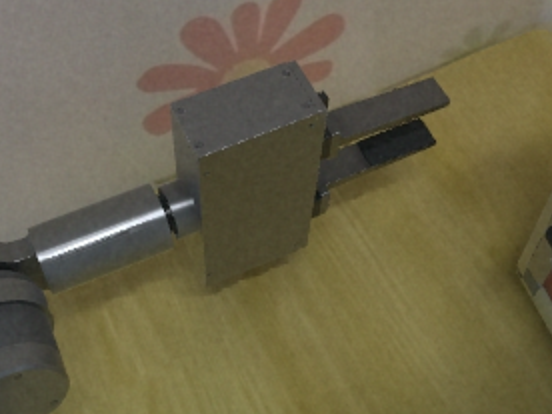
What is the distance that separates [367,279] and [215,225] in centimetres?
17.0

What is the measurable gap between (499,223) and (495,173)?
48 mm

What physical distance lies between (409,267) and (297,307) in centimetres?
9.4

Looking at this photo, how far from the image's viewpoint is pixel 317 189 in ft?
1.97

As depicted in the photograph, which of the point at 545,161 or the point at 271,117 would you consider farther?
the point at 545,161

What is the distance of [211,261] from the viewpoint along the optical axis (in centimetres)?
59.1

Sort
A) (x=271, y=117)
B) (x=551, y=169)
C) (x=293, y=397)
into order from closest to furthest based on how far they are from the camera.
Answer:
1. (x=271, y=117)
2. (x=293, y=397)
3. (x=551, y=169)

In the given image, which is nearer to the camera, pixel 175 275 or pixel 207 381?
pixel 207 381

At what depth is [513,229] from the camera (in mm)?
696

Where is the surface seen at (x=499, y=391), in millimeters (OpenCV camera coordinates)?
(158, 131, 627)

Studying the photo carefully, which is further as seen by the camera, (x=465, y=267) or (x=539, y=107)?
(x=539, y=107)

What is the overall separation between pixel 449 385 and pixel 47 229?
309 millimetres

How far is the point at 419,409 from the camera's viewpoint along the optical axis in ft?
2.04

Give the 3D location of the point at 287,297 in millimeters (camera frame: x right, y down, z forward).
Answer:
(8, 70, 666)

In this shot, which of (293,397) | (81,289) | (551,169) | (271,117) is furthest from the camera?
(551,169)

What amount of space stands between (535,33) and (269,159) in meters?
0.39

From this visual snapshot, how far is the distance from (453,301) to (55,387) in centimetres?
32.1

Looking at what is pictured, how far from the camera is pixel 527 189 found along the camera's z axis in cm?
71.5

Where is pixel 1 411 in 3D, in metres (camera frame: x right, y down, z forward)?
(-0.155, 0.115, 0.468)

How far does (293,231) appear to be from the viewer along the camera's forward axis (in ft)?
2.00

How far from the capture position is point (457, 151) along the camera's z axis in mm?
735

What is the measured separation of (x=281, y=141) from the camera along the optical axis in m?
0.51

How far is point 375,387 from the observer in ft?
2.06
